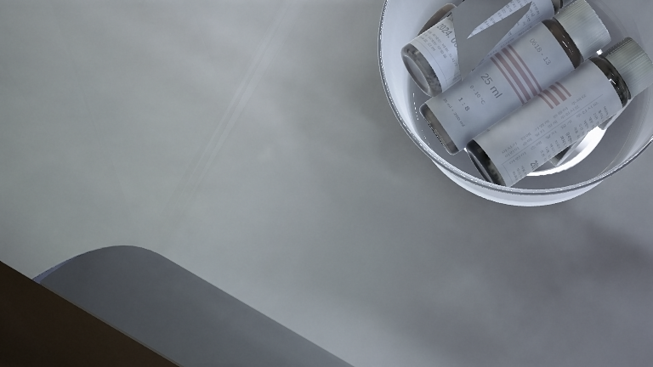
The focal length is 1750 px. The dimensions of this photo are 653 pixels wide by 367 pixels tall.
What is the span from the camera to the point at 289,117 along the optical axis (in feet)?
2.394

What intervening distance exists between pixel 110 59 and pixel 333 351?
0.156 m

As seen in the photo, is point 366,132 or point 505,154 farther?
point 366,132

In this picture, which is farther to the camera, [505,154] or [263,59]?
[263,59]

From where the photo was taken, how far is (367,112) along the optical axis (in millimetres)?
728

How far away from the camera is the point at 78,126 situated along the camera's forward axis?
28.90 inches

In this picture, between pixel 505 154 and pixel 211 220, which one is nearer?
pixel 505 154

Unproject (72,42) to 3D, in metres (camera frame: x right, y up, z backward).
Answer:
(-0.108, 0.060, -0.741)

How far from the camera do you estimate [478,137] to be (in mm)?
681

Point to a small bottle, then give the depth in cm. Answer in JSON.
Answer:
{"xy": [555, 58], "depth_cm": 67.7}

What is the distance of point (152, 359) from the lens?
1.438 metres

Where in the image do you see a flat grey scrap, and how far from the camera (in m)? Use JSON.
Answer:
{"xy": [469, 51], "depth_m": 0.678}

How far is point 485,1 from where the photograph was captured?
0.682 m

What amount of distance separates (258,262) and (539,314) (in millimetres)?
117

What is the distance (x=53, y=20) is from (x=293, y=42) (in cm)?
10.3

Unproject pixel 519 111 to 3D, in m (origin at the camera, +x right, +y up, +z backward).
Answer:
(0.075, 0.028, -0.680)

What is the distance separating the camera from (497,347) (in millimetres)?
707

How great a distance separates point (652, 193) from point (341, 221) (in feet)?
0.420

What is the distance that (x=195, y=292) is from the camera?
2.360 feet
